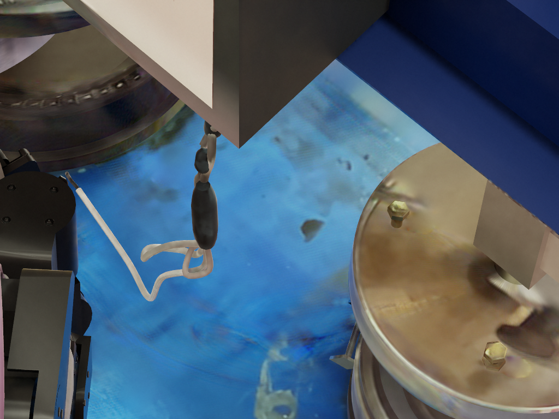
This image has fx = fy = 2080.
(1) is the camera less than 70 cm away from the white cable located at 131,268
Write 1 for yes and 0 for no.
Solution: 0
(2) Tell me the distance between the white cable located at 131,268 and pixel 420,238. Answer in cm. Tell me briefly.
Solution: The straight-line distance between the white cable located at 131,268 and pixel 420,238 is 25 cm.
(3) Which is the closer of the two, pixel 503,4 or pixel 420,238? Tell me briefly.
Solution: Of pixel 503,4 and pixel 420,238, the one in front from the camera's view is pixel 503,4.
